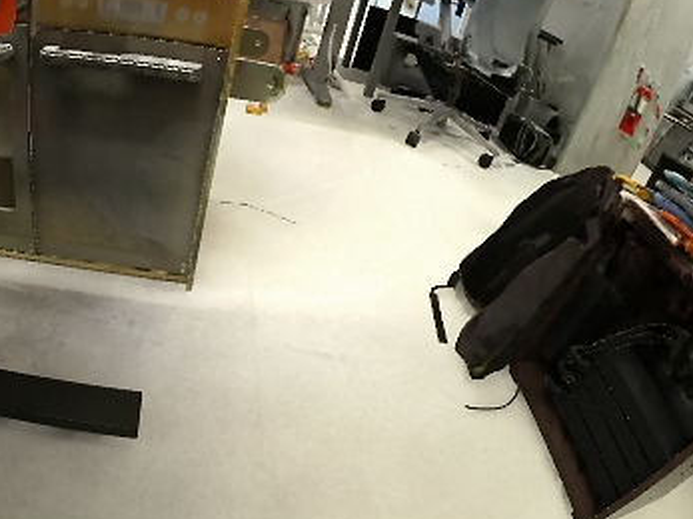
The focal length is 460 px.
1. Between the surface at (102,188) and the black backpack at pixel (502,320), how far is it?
78.9cm
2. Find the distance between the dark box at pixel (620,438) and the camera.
69.6cm
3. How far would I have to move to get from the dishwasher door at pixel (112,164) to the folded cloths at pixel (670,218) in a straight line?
91.6cm
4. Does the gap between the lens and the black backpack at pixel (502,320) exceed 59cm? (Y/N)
Y
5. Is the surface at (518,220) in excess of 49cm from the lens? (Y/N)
Y
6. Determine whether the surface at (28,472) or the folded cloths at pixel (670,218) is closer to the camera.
the surface at (28,472)
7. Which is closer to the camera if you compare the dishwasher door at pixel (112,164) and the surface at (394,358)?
the dishwasher door at pixel (112,164)
